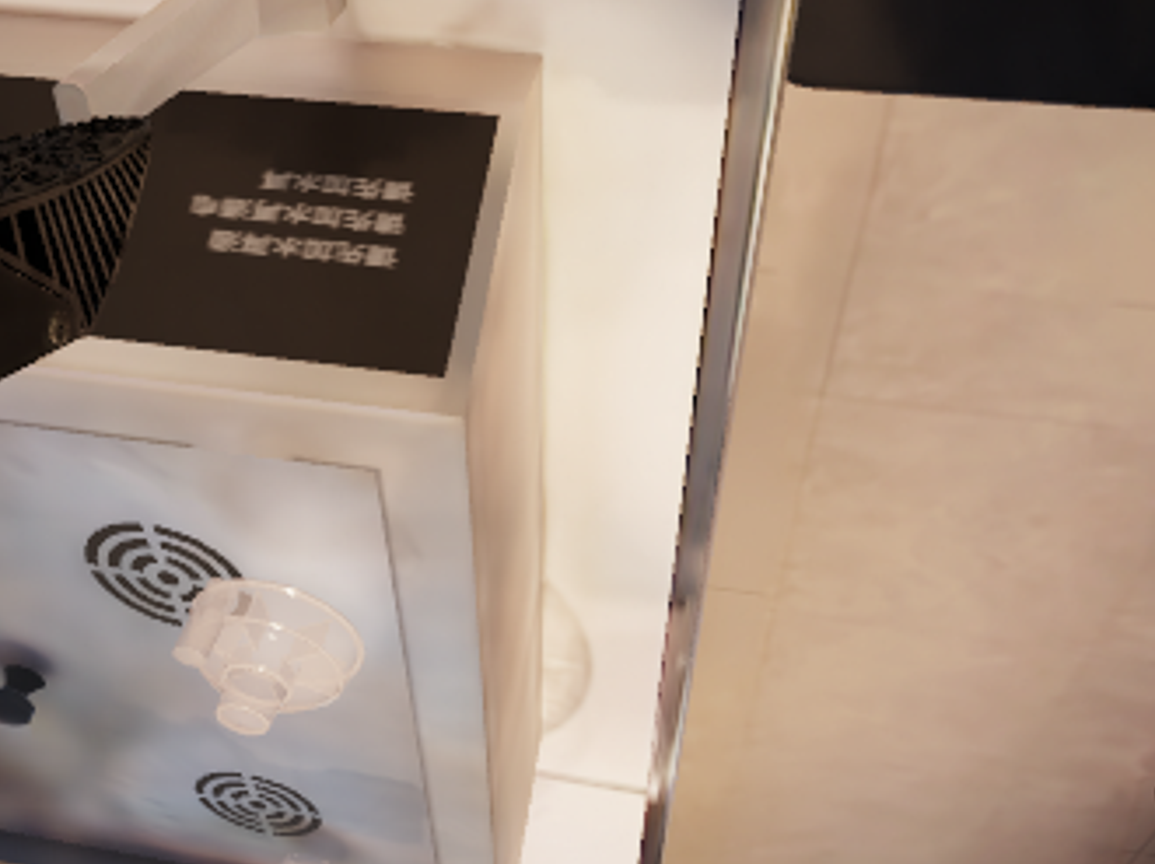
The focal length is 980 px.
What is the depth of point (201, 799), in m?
0.550
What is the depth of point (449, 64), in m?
0.376
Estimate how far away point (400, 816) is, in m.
0.522
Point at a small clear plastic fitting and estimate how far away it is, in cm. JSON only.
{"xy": [281, 662], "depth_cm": 39.3}
